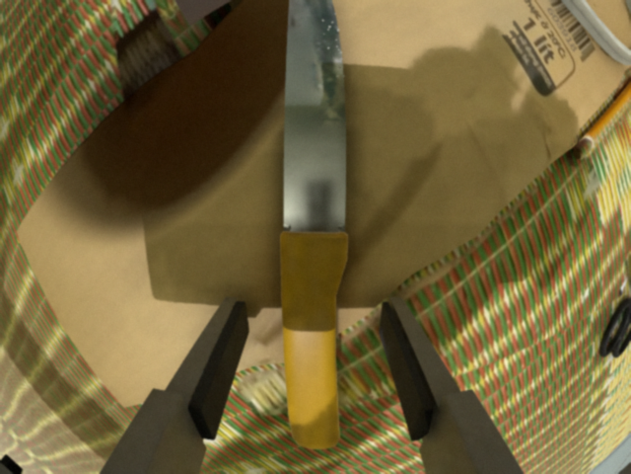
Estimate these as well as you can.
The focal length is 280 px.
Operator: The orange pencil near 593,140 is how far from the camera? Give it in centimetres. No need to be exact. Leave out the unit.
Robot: 8
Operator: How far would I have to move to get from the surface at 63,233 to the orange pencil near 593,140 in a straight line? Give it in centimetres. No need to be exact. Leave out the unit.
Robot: 25
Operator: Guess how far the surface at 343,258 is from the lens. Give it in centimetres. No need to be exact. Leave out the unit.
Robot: 8
